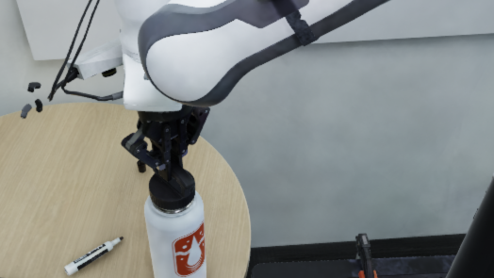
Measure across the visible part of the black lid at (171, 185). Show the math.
Real size ≈ 7.1 cm
Edges: (150, 199), (191, 173)
Size in pixels = sqrt((191 - 150)^2 + (199 - 173)^2) = 49 px
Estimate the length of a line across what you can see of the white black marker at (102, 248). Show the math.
Real size ≈ 12.0 cm
Edges: (66, 271), (123, 237)
Size in pixels = sqrt((123 - 66)^2 + (271 - 237)^2) = 66 px
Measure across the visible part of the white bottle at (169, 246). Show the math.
Real size ≈ 8.8 cm
Edges: (150, 249), (205, 243)
Size in pixels = sqrt((205 - 150)^2 + (249 - 243)^2) = 55 px
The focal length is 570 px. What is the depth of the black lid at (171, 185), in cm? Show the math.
Distance from the camera = focal length * real size / size in pixels = 570 * 7.1 / 49 = 82.6 cm
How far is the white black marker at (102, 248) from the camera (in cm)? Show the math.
Distance from the camera = focal length * real size / size in pixels = 570 * 12.0 / 66 = 103.6 cm
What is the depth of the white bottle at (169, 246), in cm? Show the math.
Distance from the camera = focal length * real size / size in pixels = 570 * 8.8 / 55 = 91.2 cm
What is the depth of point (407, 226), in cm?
186.0
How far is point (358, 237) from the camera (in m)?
0.997
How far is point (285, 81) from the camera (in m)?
1.396
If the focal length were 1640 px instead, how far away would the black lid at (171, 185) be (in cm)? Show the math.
Distance from the camera = focal length * real size / size in pixels = 1640 * 7.1 / 49 = 237.6 cm
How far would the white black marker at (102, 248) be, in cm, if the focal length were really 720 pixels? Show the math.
Distance from the camera = focal length * real size / size in pixels = 720 * 12.0 / 66 = 130.9 cm
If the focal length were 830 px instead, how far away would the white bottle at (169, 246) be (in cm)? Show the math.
Distance from the camera = focal length * real size / size in pixels = 830 * 8.8 / 55 = 132.8 cm
